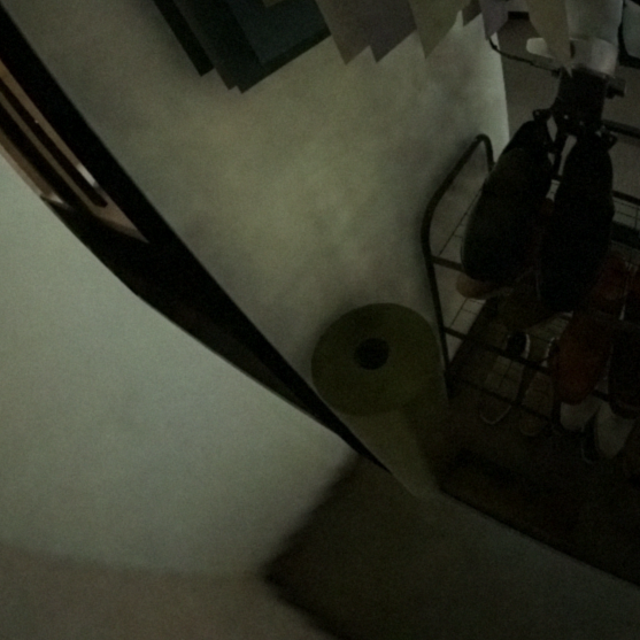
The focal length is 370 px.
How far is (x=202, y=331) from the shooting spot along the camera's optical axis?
145.3 cm

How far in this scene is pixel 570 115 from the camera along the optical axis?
0.39 m

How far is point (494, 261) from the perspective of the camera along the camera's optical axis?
45.2 cm

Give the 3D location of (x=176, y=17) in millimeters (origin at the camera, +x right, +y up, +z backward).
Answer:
(-89, 188, -165)

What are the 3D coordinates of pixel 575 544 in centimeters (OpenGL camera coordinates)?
(58.0, -50.7, -59.5)

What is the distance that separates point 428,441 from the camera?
0.46m

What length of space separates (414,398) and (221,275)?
0.700ft

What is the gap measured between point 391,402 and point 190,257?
22.9 cm

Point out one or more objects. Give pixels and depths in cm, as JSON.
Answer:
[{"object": "dark loafer", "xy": [509, 237], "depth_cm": 45.0}, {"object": "shoe rack", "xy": [461, 163], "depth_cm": 52.4}, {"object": "reddish-brown shoe", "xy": [575, 344], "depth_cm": 51.9}, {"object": "rolled mat", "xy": [392, 395], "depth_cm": 35.5}]

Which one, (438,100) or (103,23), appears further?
(438,100)

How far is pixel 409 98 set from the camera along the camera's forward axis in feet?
1.33

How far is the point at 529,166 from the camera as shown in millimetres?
446

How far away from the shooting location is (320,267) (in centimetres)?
40.0

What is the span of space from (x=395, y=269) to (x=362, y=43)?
1.262 feet

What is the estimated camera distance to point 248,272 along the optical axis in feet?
1.09

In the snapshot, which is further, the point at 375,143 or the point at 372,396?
the point at 375,143

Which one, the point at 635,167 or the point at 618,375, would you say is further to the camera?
the point at 635,167

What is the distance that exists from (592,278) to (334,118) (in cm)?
36.2
